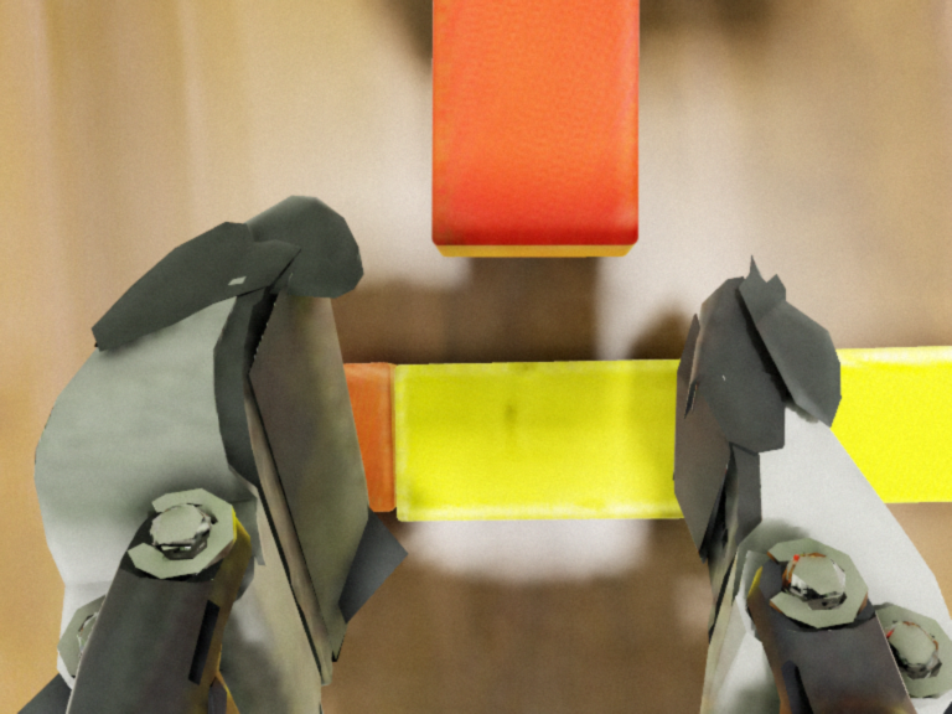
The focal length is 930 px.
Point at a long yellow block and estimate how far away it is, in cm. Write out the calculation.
Position in the image: (625, 415)
Edges: (537, 362), (540, 519)
Apparent span = sqrt((540 - 537)^2 + (519 - 362)^2) = 157 px
Actual span: about 2.9 cm
Depth = focal length * actual span / apparent span = 930 * 2.9 / 157 = 17.2 cm
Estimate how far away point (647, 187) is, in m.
0.19
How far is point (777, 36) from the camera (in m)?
0.19
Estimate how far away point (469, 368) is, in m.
0.17
